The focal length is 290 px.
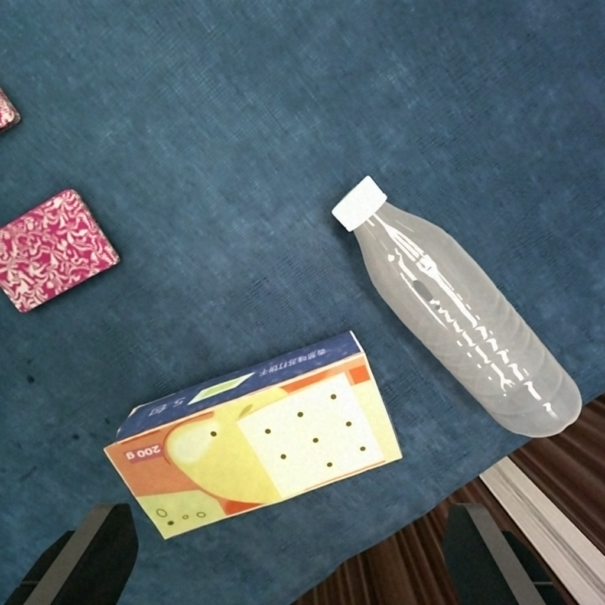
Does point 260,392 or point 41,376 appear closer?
point 260,392

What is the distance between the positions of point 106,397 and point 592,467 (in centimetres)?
56.0

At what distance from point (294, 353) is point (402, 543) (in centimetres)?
47.9

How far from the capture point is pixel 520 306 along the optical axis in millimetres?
252

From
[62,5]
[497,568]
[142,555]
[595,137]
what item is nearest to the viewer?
[497,568]

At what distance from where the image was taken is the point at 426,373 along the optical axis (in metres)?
0.263

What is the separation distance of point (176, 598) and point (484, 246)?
1.528 ft

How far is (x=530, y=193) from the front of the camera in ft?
0.753

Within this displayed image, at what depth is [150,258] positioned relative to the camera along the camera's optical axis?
0.745ft

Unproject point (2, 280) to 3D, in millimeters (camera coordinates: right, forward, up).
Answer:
(-224, 218, 17)

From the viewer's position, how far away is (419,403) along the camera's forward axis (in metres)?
0.270

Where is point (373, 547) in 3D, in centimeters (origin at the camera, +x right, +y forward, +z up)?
(13.1, 53.6, -45.0)

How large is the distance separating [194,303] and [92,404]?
0.130 metres

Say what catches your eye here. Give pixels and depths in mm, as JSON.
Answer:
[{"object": "clear plastic bottle", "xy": [476, 342], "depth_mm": 189}]

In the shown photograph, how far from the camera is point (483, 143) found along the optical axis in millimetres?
219

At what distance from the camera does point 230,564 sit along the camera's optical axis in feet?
1.000

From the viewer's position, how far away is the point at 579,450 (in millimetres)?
386

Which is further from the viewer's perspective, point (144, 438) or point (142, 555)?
point (142, 555)
